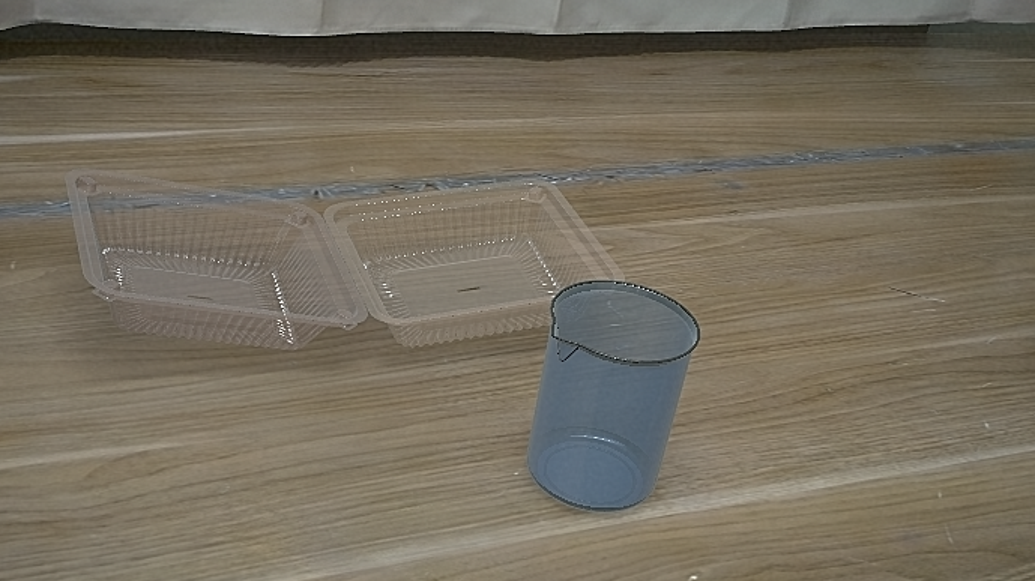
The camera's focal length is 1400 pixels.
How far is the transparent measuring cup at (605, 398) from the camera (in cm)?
69.4
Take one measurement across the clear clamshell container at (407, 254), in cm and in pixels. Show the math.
Physical size ~ 29.9 cm
Edge pixels: (81, 260), (614, 261)
Apparent size = sqrt((614 - 81)**2 + (261 - 260)**2) = 533 px
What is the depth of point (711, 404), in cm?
79.4
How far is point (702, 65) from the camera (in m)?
1.27
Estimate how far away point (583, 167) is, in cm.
103.9
